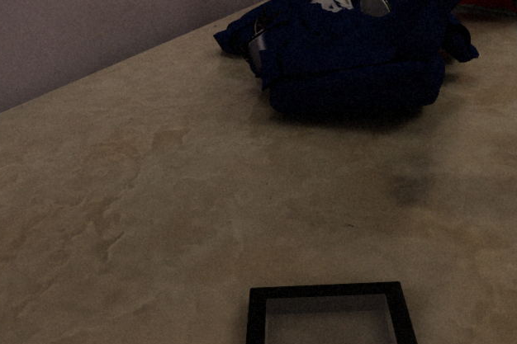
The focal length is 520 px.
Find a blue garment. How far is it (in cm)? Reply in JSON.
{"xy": [396, 73], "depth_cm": 36.6}
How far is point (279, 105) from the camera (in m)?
0.415
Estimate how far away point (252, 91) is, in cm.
49.2
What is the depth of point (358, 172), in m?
0.351
